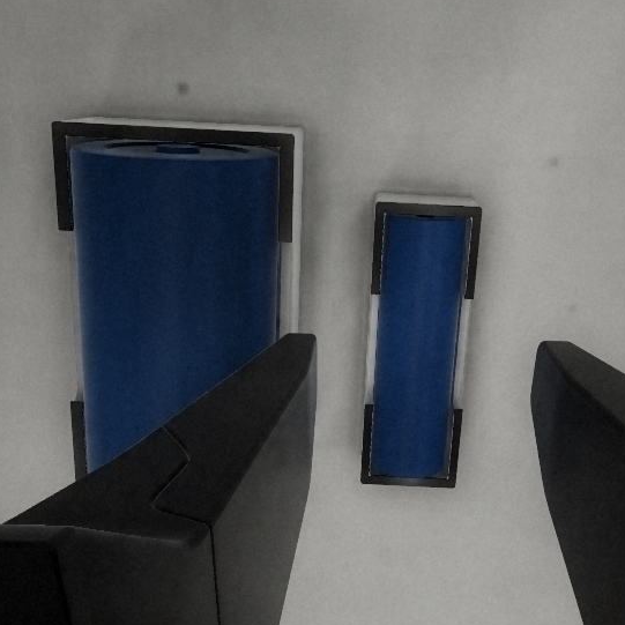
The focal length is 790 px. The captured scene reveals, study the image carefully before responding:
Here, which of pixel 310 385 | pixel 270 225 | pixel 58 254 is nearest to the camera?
pixel 310 385

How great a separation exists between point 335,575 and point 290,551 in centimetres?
8.6

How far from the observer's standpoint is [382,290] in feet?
0.469

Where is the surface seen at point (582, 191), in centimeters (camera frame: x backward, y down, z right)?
(-14.6, -2.3, 5.1)

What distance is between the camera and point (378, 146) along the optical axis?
0.146 metres

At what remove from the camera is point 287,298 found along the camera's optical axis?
138 millimetres

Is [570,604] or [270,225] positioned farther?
[570,604]

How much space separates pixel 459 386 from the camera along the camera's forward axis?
148mm

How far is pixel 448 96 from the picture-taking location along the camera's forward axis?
143 millimetres

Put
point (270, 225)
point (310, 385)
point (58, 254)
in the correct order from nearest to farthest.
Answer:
point (310, 385)
point (270, 225)
point (58, 254)

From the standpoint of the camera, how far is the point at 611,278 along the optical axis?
0.492ft

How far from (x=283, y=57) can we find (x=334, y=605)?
0.116 metres

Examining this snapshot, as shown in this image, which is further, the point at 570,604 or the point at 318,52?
the point at 570,604

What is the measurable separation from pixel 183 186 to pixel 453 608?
11.3 centimetres

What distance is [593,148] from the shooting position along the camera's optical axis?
14.4 cm

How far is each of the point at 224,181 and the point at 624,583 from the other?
0.078 metres

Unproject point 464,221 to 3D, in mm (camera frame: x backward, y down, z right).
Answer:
(-138, -16, 27)

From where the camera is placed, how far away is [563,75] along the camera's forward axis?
0.141 metres

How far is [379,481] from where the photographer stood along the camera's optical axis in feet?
0.495

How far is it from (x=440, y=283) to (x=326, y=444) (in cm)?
4.6

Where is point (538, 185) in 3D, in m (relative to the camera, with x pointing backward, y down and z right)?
(-0.146, -0.024, 0.043)

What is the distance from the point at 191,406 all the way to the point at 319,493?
91mm

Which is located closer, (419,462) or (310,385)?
(310,385)
